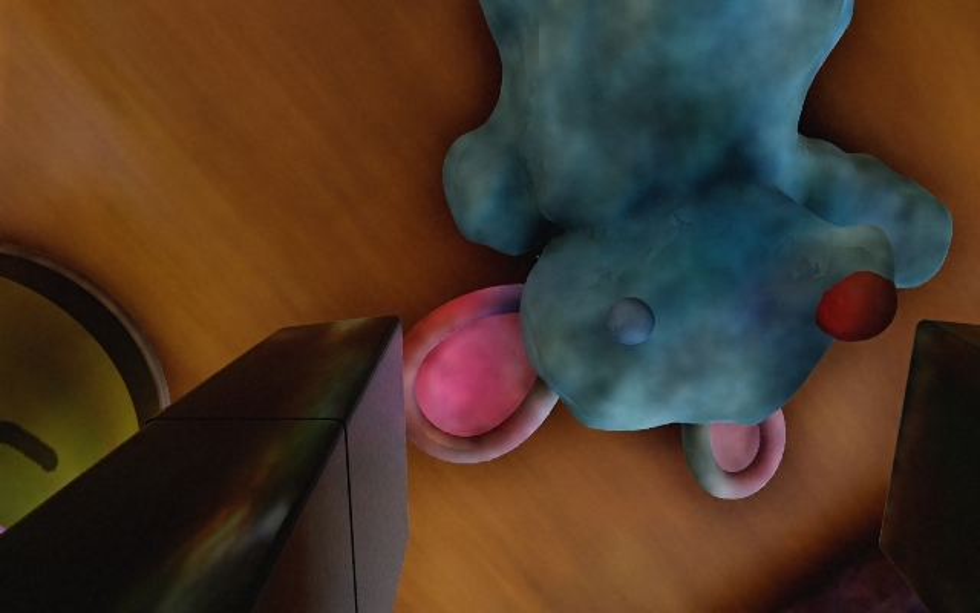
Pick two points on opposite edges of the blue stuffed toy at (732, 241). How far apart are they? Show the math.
Real size ≈ 5.4 cm
Edges: (448, 204), (938, 269)
Size in pixels = sqrt((938 - 448)^2 + (269 - 204)^2) = 494 px
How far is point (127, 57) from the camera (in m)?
0.096
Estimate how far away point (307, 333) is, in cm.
7.5
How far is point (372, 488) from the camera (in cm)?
6.6
